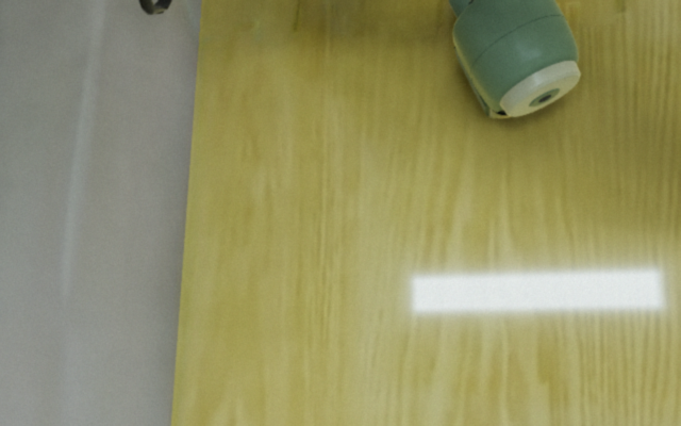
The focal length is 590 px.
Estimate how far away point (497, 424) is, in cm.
38.3
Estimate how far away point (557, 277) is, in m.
0.388
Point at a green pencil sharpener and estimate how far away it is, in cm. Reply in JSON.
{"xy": [516, 69], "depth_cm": 34.0}
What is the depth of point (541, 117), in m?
0.405
